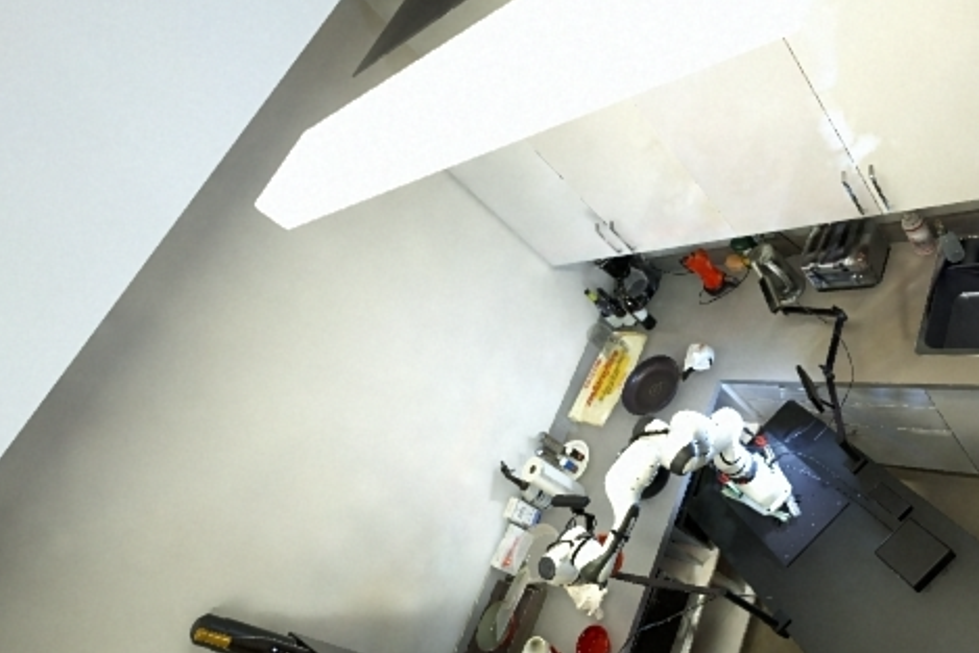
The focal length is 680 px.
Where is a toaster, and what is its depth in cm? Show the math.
Position in the image: (850, 268)
Opposite edges: (799, 262), (890, 249)
Apparent size = sqrt((890 - 799)^2 + (262 - 249)^2) = 92 px
True size: about 35.1 cm
Distance = focal length * true size / apparent size = 680 * 35.1 / 92 = 259.4 cm
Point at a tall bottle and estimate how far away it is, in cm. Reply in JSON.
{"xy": [272, 651], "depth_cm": 219.1}
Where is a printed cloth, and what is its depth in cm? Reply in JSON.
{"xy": [604, 395], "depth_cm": 334.0}
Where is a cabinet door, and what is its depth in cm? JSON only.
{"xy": [629, 190], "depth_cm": 255.5}
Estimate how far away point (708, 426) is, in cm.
211.3
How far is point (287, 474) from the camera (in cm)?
246.0
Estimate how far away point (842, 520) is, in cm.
226.7
